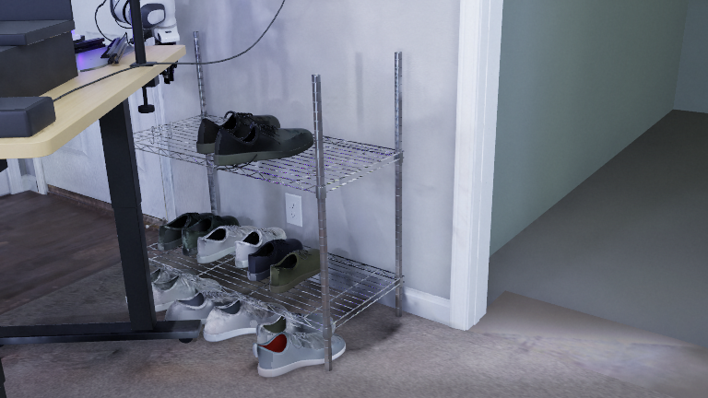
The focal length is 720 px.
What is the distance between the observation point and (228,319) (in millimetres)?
2301

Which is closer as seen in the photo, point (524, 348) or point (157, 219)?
point (524, 348)

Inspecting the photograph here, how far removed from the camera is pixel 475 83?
2.06 meters

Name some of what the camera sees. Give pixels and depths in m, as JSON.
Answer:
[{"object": "wire shoe rack", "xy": [398, 292], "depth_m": 2.392}, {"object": "black shoe", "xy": [235, 149], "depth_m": 2.109}, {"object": "running shoe", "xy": [277, 357], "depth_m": 2.095}, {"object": "olive shoe", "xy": [286, 273], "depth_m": 2.272}]

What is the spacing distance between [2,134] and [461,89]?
1319 mm

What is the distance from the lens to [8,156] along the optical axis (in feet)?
3.55

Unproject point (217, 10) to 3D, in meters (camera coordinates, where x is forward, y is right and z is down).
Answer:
(2.585, -0.492, -0.678)

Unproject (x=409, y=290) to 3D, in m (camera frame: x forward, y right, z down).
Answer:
(2.431, 0.189, 0.310)

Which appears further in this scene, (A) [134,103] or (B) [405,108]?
(A) [134,103]

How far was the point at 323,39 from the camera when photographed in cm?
234.3

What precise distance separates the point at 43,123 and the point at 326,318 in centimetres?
111.9

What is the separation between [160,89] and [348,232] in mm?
1002

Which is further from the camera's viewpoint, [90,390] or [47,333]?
[47,333]

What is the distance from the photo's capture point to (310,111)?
2.47 m

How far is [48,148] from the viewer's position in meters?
1.09

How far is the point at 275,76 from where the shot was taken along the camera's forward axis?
8.250 feet

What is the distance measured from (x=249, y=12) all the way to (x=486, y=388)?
1471mm

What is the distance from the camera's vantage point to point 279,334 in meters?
2.17
